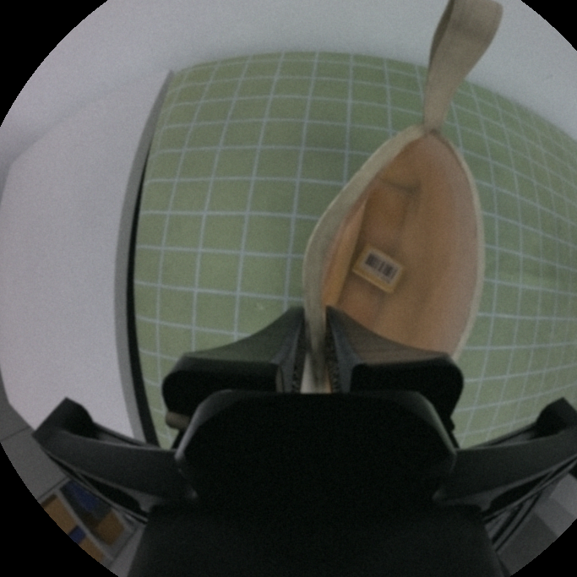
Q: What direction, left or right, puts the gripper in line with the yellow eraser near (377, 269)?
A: Right for the yellow eraser near (377, 269).
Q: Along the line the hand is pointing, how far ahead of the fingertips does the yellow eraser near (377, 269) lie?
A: Estimated 6 cm.
